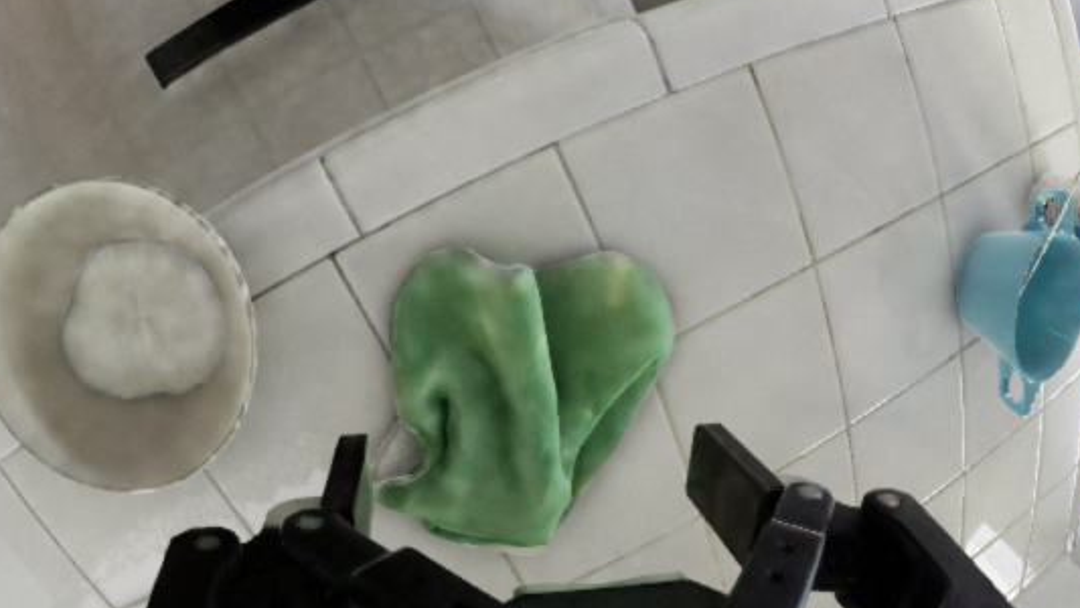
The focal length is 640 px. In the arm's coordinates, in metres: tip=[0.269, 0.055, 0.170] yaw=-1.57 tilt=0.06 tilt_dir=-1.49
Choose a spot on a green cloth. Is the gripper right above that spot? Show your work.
Green cloth: pixel (515, 382)
Where the gripper would land: (472, 330)
Error right in the picture: about 0.016 m
Error up in the picture: about -0.018 m
Picture right, in the arm's axes = (cos(yaw), sin(yaw)) = (cos(-1.57), sin(-1.57)) = (0.001, -1.000)
Picture up, in the arm's axes = (-sin(yaw), cos(yaw)) = (1.000, 0.001)
Move = error right * picture right + error up * picture up = 0.016 * (0.001, -1.000) + (-0.018) * (1.000, 0.001) = (-0.018, -0.016) m
New position = tip + move = (0.269, 0.055) + (-0.018, -0.016) = (0.251, 0.039) m
Distance to move = sqrt((-0.018)^2 + (-0.016)^2) = 0.024 m
Lined up (within 0.02 m)? 0.024 >= 0.02, so no
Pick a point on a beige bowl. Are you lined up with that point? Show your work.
Beige bowl: pixel (94, 339)
Where the gripper would land: (472, 330)
Error right in the picture: about -0.172 m
Error up in the picture: about 0.007 m
Picture right, in the arm's axes = (cos(yaw), sin(yaw)) = (cos(-1.57), sin(-1.57)) = (0.001, -1.000)
Picture up, in the arm's axes = (-sin(yaw), cos(yaw)) = (1.000, 0.001)
Move = error right * picture right + error up * picture up = -0.172 * (0.001, -1.000) + 0.007 * (1.000, 0.001) = (0.007, 0.172) m
New position = tip + move = (0.269, 0.055) + (0.007, 0.172) = (0.276, 0.227) m
Distance to move = sqrt(0.007^2 + 0.172^2) = 0.172 m
Lined up (within 0.02 m)? 0.172 >= 0.02, so no
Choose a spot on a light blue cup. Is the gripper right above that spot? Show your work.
Light blue cup: pixel (1040, 343)
Where the gripper would land: (472, 330)
Error right in the picture: about 0.381 m
Error up in the picture: about -0.005 m
Picture right, in the arm's axes = (cos(yaw), sin(yaw)) = (cos(-1.57), sin(-1.57)) = (0.001, -1.000)
Picture up, in the arm's axes = (-sin(yaw), cos(yaw)) = (1.000, 0.001)
Move = error right * picture right + error up * picture up = 0.381 * (0.001, -1.000) + (-0.005) * (1.000, 0.001) = (-0.005, -0.381) m
New position = tip + move = (0.269, 0.055) + (-0.005, -0.381) = (0.264, -0.326) m
Distance to move = sqrt((-0.005)^2 + (-0.381)^2) = 0.381 m
Lined up (within 0.02 m)? 0.381 >= 0.02, so no
